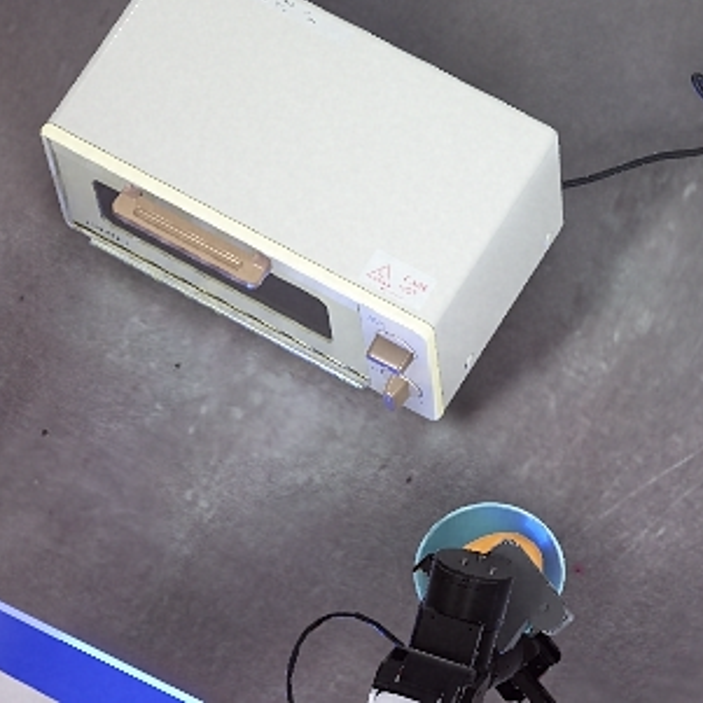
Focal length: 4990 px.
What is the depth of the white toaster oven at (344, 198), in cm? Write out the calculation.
True span ≈ 39.1 cm
Edge pixels: (91, 59), (518, 294)
Apparent span = √((518 − 91)² + (294 − 59)²) = 487 px
Distance from the camera = focal length × true span ÷ apparent span = 4990 × 39.1 ÷ 487 = 400.6 cm
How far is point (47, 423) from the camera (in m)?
4.060
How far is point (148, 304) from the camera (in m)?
4.105
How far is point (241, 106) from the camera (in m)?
3.951
